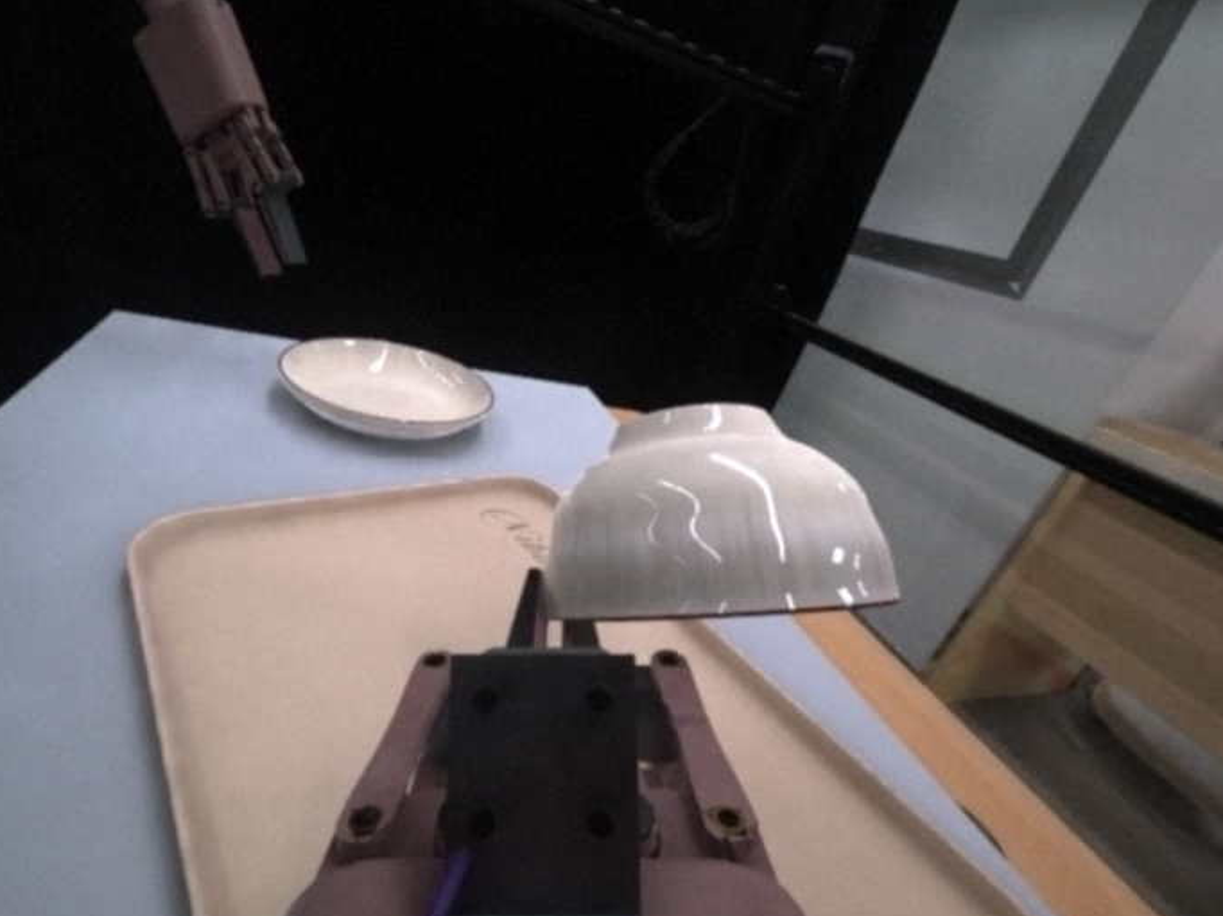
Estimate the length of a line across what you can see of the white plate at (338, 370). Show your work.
Physical size ≈ 17.7 cm
Opposite edges: (278, 367), (489, 409)
Apparent size = √((489 - 278)² + (409 - 367)²) = 215 px
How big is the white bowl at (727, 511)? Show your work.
Physical size ≈ 9.4 cm
Opposite edges: (552, 520), (867, 502)
Apparent size = √((867 - 552)² + (520 - 502)²) = 316 px
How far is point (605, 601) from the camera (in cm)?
16.0
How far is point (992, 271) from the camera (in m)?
1.29
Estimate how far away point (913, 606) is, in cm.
137.5
